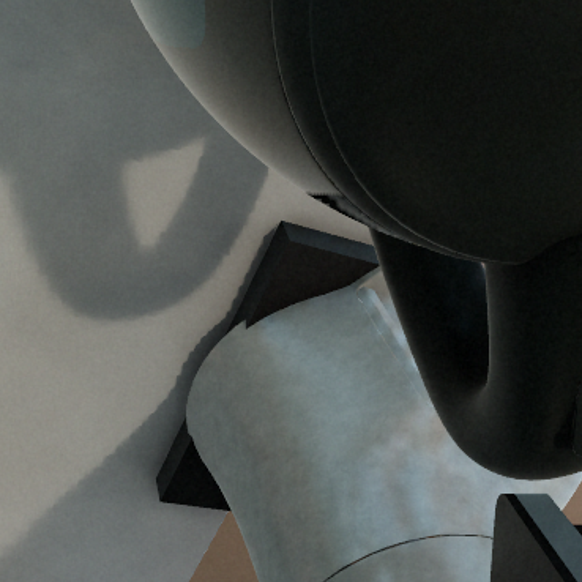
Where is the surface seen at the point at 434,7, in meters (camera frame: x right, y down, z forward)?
(0.021, -0.042, 0.145)

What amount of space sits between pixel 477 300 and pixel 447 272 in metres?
0.015

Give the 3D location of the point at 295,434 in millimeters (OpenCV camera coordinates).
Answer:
(2, 61, 400)

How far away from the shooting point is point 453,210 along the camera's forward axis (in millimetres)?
171

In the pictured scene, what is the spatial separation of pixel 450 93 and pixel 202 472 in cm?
36.9

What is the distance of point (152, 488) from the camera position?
0.515 metres

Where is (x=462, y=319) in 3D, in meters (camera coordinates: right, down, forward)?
(0.051, 0.009, 0.285)

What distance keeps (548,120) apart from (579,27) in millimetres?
16

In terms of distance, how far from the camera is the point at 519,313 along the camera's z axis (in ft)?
0.641

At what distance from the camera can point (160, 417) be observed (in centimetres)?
48.6

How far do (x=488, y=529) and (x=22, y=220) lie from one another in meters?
0.229

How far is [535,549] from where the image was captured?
4.96 inches

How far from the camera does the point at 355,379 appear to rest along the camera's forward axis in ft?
1.330

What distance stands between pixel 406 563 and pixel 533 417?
149mm

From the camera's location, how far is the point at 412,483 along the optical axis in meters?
0.369

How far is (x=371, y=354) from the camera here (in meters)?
0.411

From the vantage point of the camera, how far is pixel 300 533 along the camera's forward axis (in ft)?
1.214
